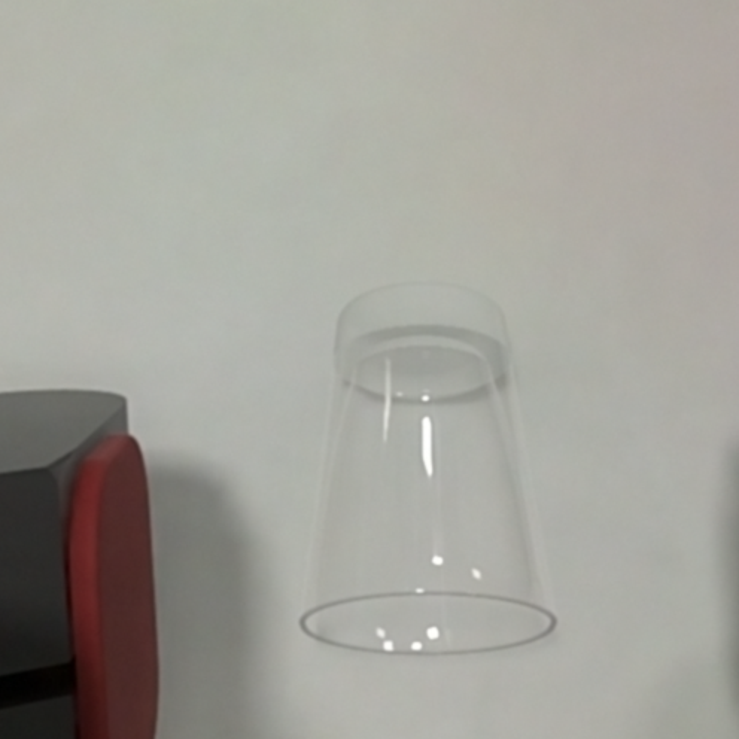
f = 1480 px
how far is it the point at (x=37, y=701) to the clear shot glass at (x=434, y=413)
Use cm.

~7.5 cm

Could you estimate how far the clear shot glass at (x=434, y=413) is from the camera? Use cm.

~19.0 cm

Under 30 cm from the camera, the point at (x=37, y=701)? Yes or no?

yes

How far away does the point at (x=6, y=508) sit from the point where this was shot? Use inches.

~4.9 in

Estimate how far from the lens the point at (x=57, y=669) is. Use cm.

~13.7 cm

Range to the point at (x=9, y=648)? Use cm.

~12.7 cm

